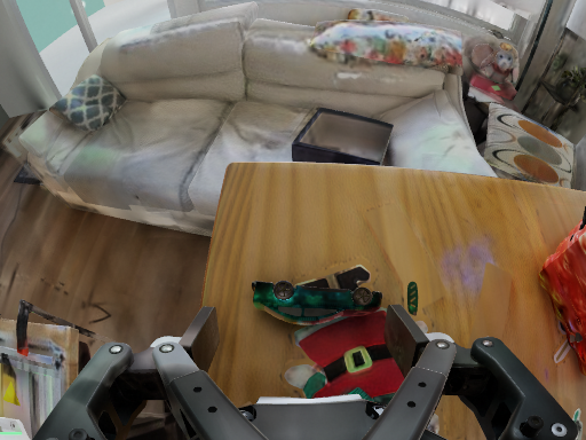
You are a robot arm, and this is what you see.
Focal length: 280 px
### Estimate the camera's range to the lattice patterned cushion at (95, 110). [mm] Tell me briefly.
Somewhere near 1077 millimetres.

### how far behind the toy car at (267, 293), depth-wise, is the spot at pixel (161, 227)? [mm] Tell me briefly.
1121 millimetres more distance.

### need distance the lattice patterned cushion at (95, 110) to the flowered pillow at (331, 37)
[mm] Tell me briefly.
~1183 millimetres

